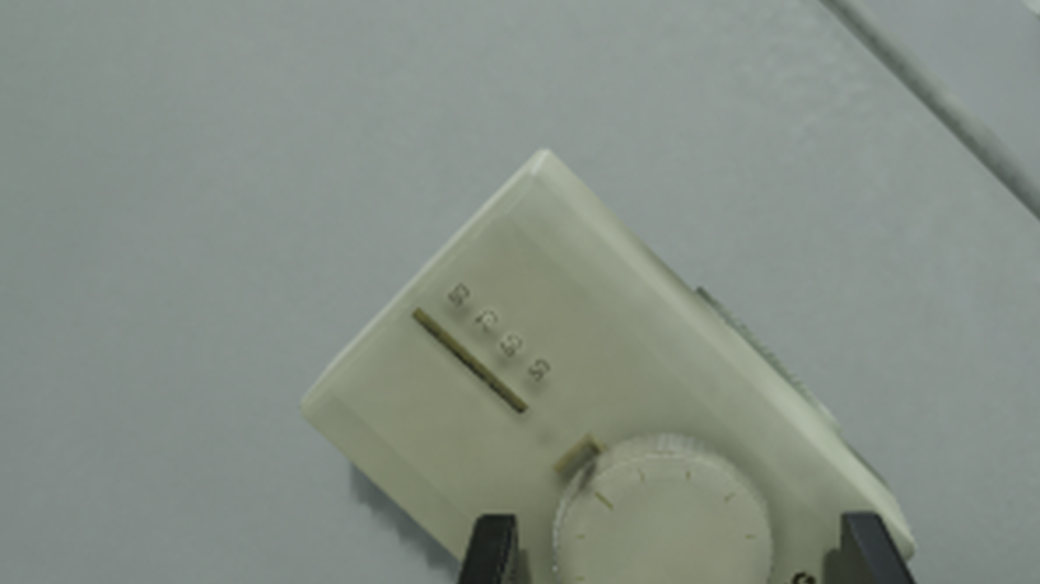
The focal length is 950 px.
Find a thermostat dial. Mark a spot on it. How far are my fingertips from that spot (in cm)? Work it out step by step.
Where the fingertips would meet: at (677, 546), depth: about 18.1 cm
Thermostat dial: at (660, 575), depth: about 18.7 cm
Ahead = object depth - fingertip depth = 18.7 - 18.1 = 0.6 cm
Right of the fingertips: about -0.3 cm
Down from the fingertips: about 0.8 cm
Straight-line distance = sqrt(ahead^2 + right^2 + down^2) = sqrt(0.6^2 + (-0.3)^2 + 0.8^2) = 1.0 cm
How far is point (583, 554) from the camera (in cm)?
18.7
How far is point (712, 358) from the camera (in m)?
0.191
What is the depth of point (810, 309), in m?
0.230
